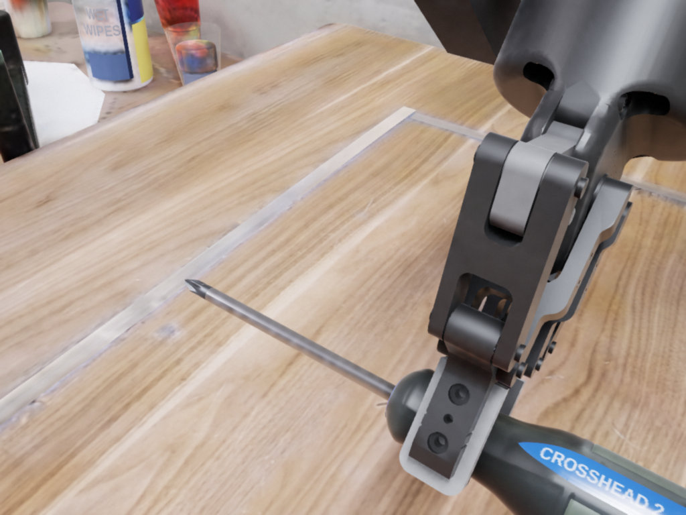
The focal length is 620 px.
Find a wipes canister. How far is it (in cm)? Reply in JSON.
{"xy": [125, 70], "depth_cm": 100.6}
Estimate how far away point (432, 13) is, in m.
0.236
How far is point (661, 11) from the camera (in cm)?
16.4
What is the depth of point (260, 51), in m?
1.133
